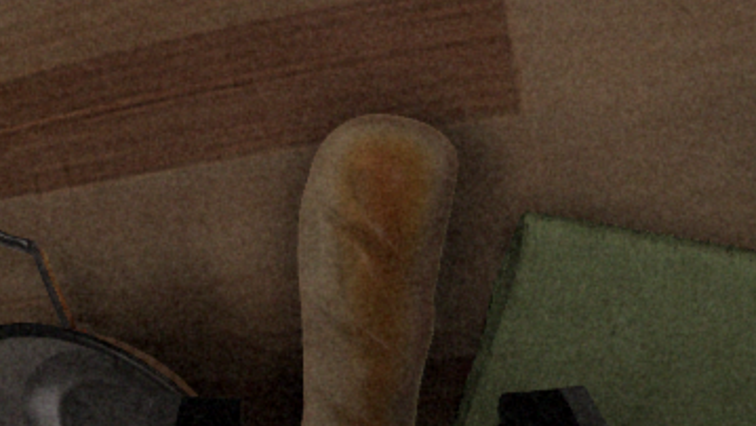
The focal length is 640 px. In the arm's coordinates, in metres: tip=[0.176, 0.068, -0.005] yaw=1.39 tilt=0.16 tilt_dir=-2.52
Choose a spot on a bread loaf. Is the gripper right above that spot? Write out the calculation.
Bread loaf: pixel (394, 252)
Spot straight below the gripper: (375, 350)
Error right in the picture ≈ 0.003 m
Error up in the picture ≈ 0.021 m
Picture right, in the arm's axes = (cos(yaw), sin(yaw)) = (cos(1.39), sin(1.39)) = (0.180, 0.984)
Picture up, in the arm's axes = (-sin(yaw), cos(yaw)) = (-0.984, 0.180)
Move = error right × picture right + error up × picture up = 0.003 × (0.180, 0.984) + 0.021 × (-0.984, 0.180) = (-0.020, 0.007) m
Target = tip + move = (0.176, 0.068) + (-0.020, 0.007) = (0.156, 0.075) m
Length of the move = √((-0.020)² + 0.007²) = 0.021 m
Lined up (within 0.02 m)? 0.021 ≥ 0.02, so no
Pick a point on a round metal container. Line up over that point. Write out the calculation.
Round metal container: pixel (57, 384)
Spot straight below the gripper: (375, 350)
Error right in the picture ≈ -0.092 m
Error up in the picture ≈ -0.034 m
Picture right, in the arm's axes = (cos(yaw), sin(yaw)) = (cos(1.39), sin(1.39)) = (0.180, 0.984)
Picture up, in the arm's axes = (-sin(yaw), cos(yaw)) = (-0.984, 0.180)
Move = error right × picture right + error up × picture up = -0.092 × (0.180, 0.984) + (-0.034) × (-0.984, 0.180) = (0.017, -0.097) m
Target = tip + move = (0.176, 0.068) + (0.017, -0.097) = (0.193, -0.029) m
Length of the move = √(0.017² + (-0.097)²) = 0.098 m
Lined up before moving (within 0.02 m)? 0.098 ≥ 0.02, so no
